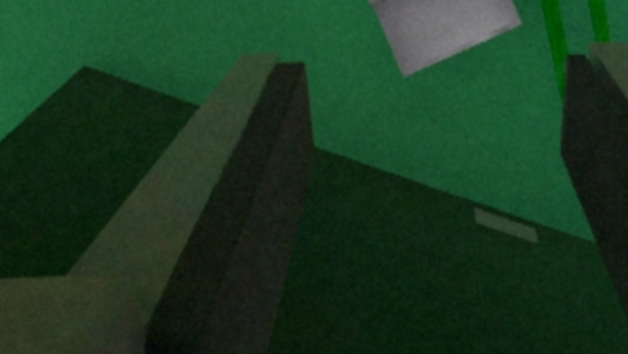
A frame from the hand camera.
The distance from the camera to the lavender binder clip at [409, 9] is 92 mm.
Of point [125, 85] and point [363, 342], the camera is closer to point [363, 342].
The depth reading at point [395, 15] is 93 mm.
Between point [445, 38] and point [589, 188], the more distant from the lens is point [445, 38].
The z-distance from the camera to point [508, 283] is 94 mm.
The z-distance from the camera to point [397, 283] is 87 mm.
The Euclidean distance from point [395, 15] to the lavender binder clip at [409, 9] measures 2 mm.
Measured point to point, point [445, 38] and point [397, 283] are 31 mm apart.
